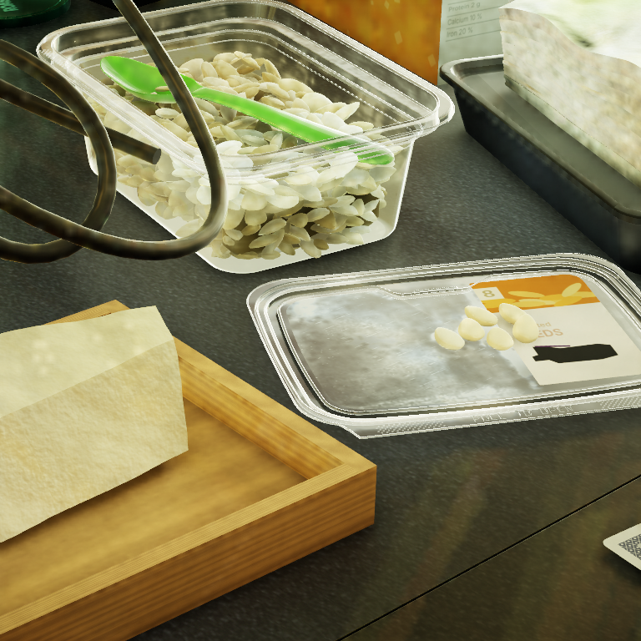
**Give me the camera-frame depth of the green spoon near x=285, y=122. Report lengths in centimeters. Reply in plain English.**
The green spoon near x=285, y=122 is at a depth of 91.5 centimetres.

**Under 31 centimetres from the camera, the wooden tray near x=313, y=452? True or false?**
False

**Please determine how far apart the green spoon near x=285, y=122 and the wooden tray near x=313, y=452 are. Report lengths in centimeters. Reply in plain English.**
The direct distance between the green spoon near x=285, y=122 and the wooden tray near x=313, y=452 works out to 23.9 centimetres.

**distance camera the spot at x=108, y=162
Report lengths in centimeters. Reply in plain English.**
The spot at x=108, y=162 has a depth from the camera of 51.2 centimetres.

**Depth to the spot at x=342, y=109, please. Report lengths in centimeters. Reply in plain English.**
The range from the camera to the spot at x=342, y=109 is 94.5 centimetres.

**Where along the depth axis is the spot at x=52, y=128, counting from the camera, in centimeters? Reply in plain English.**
The estimated depth of the spot at x=52, y=128 from the camera is 103.1 centimetres.

